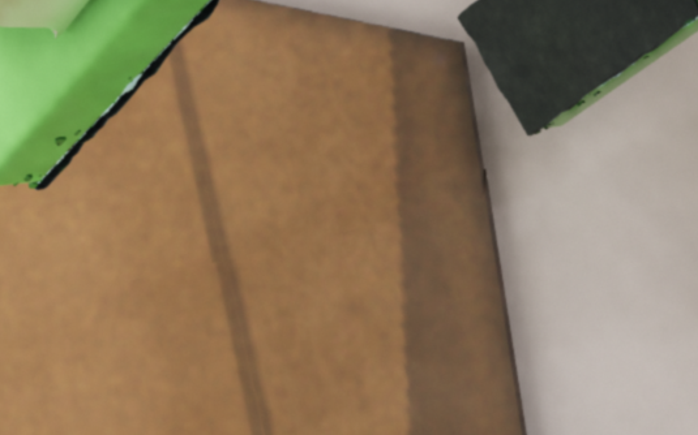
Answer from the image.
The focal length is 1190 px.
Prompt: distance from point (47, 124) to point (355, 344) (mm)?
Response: Just about 110 mm.

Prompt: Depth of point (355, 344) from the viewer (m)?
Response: Looks like 0.208 m.

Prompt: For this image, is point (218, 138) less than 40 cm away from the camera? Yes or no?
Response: Yes

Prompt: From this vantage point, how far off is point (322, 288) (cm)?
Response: Roughly 21.1 cm.

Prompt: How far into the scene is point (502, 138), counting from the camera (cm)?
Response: Approximately 22.4 cm.

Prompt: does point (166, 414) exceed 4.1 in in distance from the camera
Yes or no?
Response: Yes

